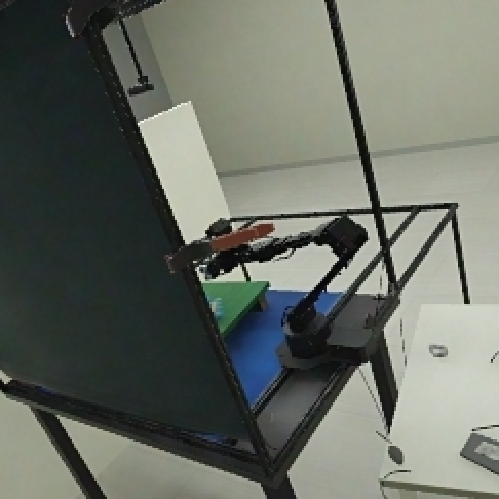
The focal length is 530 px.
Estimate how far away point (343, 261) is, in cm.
124.9
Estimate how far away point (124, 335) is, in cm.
122.2
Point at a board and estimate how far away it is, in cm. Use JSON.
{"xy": [233, 306], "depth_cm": 173.1}
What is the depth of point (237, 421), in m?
1.149
